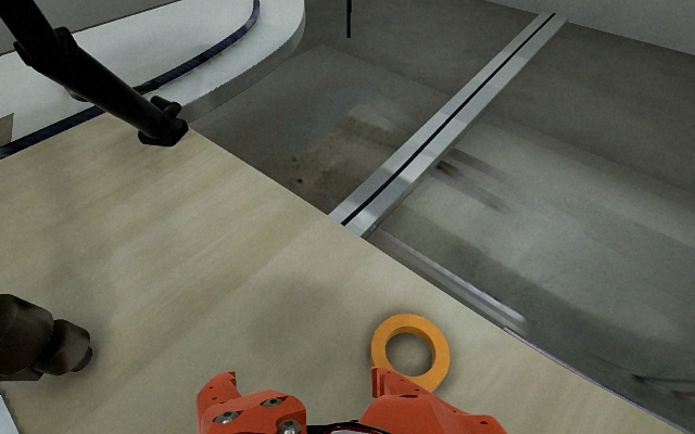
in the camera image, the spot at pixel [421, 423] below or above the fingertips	below
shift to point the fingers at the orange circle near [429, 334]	right by 5 cm, up by 0 cm
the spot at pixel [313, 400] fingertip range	4 cm
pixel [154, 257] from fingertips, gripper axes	left by 13 cm, up by 4 cm, forward by 9 cm
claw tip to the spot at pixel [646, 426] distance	16 cm
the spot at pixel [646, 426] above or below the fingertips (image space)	below
